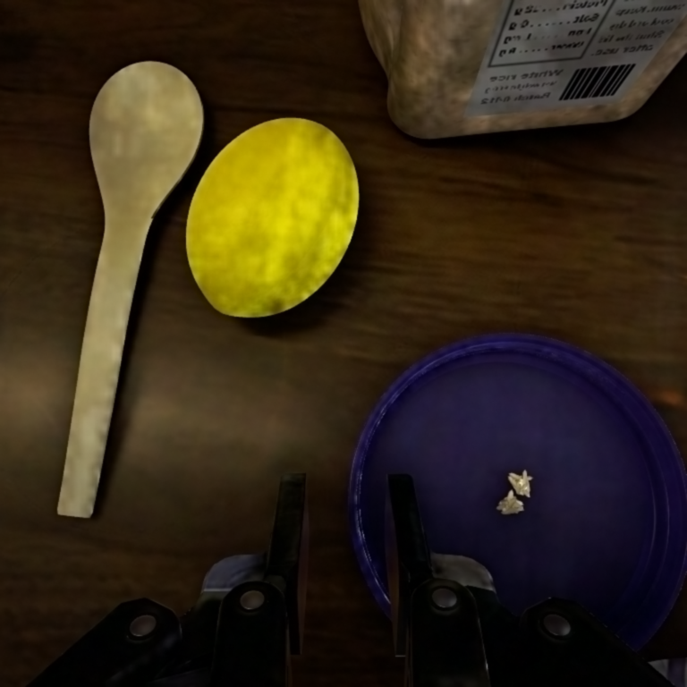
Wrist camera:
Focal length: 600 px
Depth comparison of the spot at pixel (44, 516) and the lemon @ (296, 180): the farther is the spot at pixel (44, 516).
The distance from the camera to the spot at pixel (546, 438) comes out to 181 millimeters.
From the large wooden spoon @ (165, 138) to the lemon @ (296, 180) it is 74 millimeters.
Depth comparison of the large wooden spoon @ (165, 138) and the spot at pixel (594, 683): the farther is the large wooden spoon @ (165, 138).
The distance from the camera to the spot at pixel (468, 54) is 160 millimeters.
